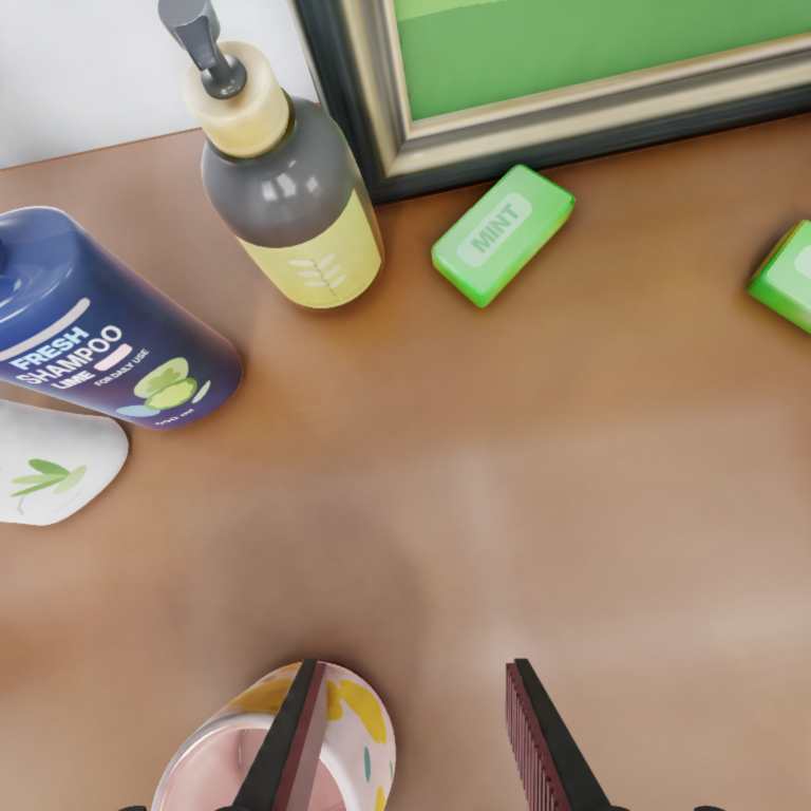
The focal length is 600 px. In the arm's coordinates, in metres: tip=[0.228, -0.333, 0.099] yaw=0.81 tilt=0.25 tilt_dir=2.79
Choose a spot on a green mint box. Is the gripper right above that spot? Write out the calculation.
Green mint box: at (508, 233)
Spot straight below the gripper: (438, 612)
Gap right in the image ≈ 0.046 m
Gap up in the image ≈ 0.229 m
Image right, in the arm's axes = (cos(yaw), sin(yaw)) = (cos(0.81), sin(0.81)) = (0.689, 0.724)
Image up, in the arm's axes = (-sin(yaw), cos(yaw)) = (-0.724, 0.689)
Move = gap right · image right + gap up · image up = 0.046 · (0.689, 0.724) + 0.229 · (-0.724, 0.689) = (-0.134, 0.191) m
Goal = tip + move = (0.228, -0.333) + (-0.134, 0.191) = (0.094, -0.142) m
Length of the move = √((-0.134)² + 0.191²) = 0.233 m
Lined up (within 0.02 m)? 0.233 ≥ 0.02, so no
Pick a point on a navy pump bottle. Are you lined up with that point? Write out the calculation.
Navy pump bottle: at (65, 276)
Spot straight below the gripper: (438, 612)
Gap right in the image ≈ -0.132 m
Gap up in the image ≈ 0.148 m
Image right, in the arm's axes = (cos(yaw), sin(yaw)) = (cos(0.81), sin(0.81)) = (0.689, 0.724)
Image up, in the arm's axes = (-sin(yaw), cos(yaw)) = (-0.724, 0.689)
Move = gap right · image right + gap up · image up = -0.132 · (0.689, 0.724) + 0.148 · (-0.724, 0.689) = (-0.198, 0.006) m
Goal = tip + move = (0.228, -0.333) + (-0.198, 0.006) = (0.030, -0.327) m
Length of the move = √((-0.198)² + 0.006²) = 0.198 m
Lined up (within 0.02 m)? 0.198 ≥ 0.02, so no
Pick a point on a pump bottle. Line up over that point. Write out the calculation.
Pump bottle: at (303, 195)
Spot straight below the gripper: (438, 612)
Gap right in the image ≈ -0.054 m
Gap up in the image ≈ 0.200 m
Image right, in the arm's axes = (cos(yaw), sin(yaw)) = (cos(0.81), sin(0.81)) = (0.689, 0.724)
Image up, in the arm's axes = (-sin(yaw), cos(yaw)) = (-0.724, 0.689)
Move = gap right · image right + gap up · image up = -0.054 · (0.689, 0.724) + 0.200 · (-0.724, 0.689) = (-0.182, 0.099) m
Goal = tip + move = (0.228, -0.333) + (-0.182, 0.099) = (0.046, -0.234) m
Length of the move = √((-0.182)² + 0.099²) = 0.207 m
Lined up to begin with (within 0.02 m)? 0.207 ≥ 0.02, so no
